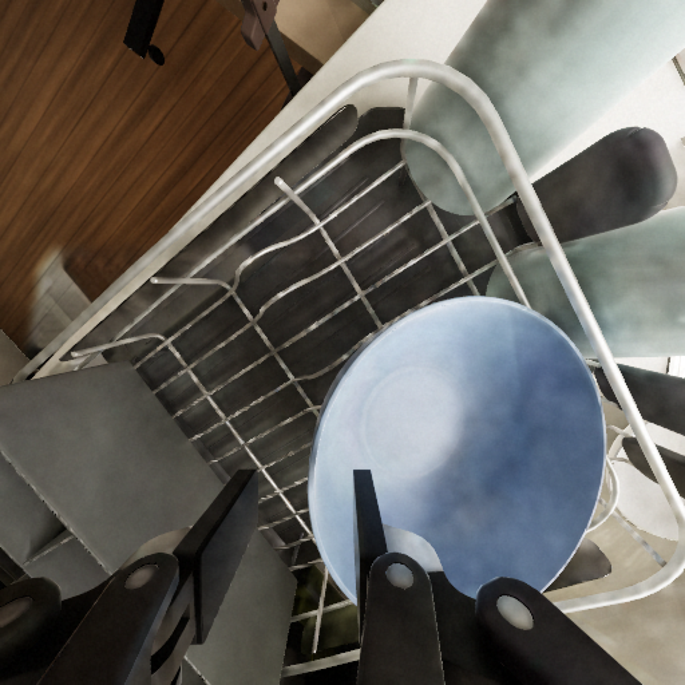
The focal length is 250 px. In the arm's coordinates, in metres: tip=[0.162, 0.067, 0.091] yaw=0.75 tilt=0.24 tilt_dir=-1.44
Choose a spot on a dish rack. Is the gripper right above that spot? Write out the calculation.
Dish rack: at (571, 194)
Going straight down, the gripper lands at: (313, 470)
Offset right in the picture ≈ 0.114 m
Offset up in the picture ≈ 0.119 m
Picture right, in the arm's axes = (cos(yaw), sin(yaw)) = (cos(0.75), sin(0.75)) = (0.732, 0.682)
Picture up, in the arm's axes = (-sin(yaw), cos(yaw)) = (-0.682, 0.732)
Move = offset right × picture right + offset up × picture up = 0.114 × (0.732, 0.682) + 0.119 × (-0.682, 0.732) = (0.002, 0.165) m
New position = tip + move = (0.162, 0.067) + (0.002, 0.165) = (0.164, 0.232) m
Length of the move = √(0.002² + 0.165²) = 0.165 m
Lined up (within 0.02 m)? 0.165 ≥ 0.02, so no
